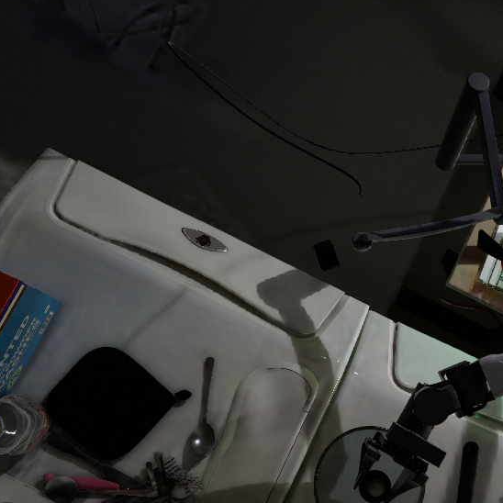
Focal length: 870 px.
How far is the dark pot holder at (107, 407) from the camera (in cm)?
152.9
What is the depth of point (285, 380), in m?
1.559
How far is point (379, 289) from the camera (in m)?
2.545
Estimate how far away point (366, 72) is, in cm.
266.0
